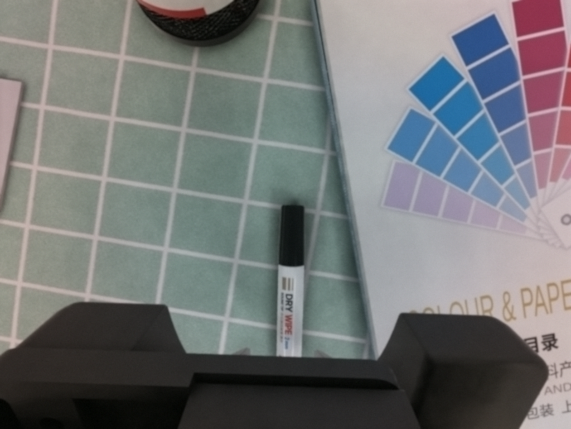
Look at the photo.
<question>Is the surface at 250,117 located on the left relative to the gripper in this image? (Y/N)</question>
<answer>Y</answer>
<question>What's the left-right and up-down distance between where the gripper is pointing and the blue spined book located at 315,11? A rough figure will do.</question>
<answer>right: 2 centimeters, up: 18 centimeters</answer>
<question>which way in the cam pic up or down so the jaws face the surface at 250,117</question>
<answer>up</answer>
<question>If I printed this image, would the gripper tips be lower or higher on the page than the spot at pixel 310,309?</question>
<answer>lower</answer>
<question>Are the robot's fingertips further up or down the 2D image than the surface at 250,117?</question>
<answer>down</answer>
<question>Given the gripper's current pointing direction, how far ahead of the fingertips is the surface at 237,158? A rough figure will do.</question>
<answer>6 centimeters</answer>
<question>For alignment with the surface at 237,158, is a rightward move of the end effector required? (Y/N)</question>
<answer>N</answer>
